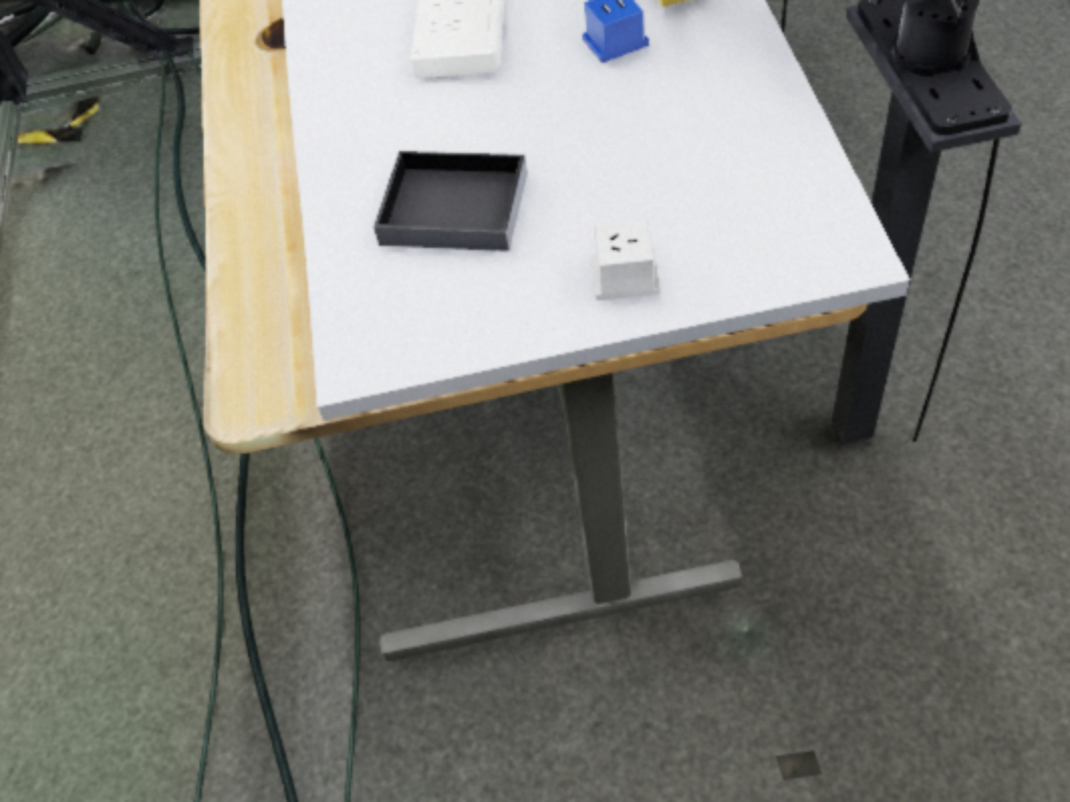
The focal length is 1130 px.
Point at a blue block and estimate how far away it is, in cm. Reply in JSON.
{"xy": [621, 13], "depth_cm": 110.1}
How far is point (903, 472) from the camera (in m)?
1.492
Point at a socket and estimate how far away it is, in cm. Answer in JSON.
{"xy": [635, 266], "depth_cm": 90.6}
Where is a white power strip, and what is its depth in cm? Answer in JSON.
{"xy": [458, 15], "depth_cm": 116.2}
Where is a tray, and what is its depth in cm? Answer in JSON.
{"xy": [442, 214], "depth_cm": 101.8}
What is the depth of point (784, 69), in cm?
109.0
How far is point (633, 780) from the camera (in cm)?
129.2
